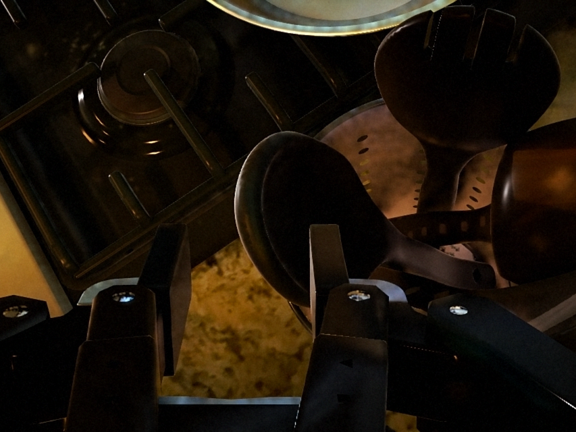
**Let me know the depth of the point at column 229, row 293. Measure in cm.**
Its depth is about 45.9cm.

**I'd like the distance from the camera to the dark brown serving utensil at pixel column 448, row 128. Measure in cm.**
That's 27.3cm.

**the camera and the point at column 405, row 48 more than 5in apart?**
Yes

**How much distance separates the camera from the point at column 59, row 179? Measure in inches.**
20.7in from the camera.

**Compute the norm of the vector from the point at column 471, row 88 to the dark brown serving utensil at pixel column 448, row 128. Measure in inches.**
About 1.3in.

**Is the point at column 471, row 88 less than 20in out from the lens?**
Yes

